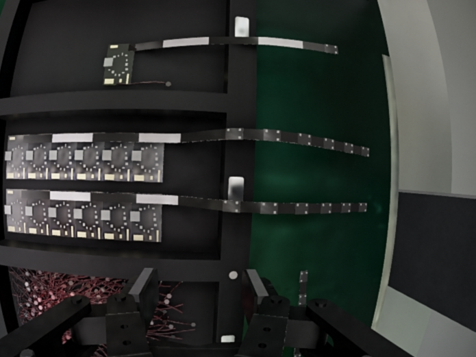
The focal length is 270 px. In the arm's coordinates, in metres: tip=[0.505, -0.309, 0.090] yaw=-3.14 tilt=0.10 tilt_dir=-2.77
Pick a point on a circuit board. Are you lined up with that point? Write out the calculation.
Circuit board: pixel (113, 68)
Where the gripper would land: (196, 267)
Error right in the picture: about -0.066 m
Error up in the picture: about 0.145 m
Picture right, in the arm's axes = (cos(yaw), sin(yaw)) = (cos(-3.14), sin(-3.14)) = (-1.000, -0.002)
Picture up, in the arm's axes = (-sin(yaw), cos(yaw)) = (0.002, -1.000)
Move = error right * picture right + error up * picture up = -0.066 * (-1.000, -0.002) + 0.145 * (0.002, -1.000) = (0.066, -0.145) m
Target = tip + move = (0.505, -0.309) + (0.066, -0.145) = (0.571, -0.454) m
Length of the move = sqrt(0.066^2 + (-0.145)^2) = 0.159 m
Lined up (within 0.02 m)? 0.159 >= 0.02, so no
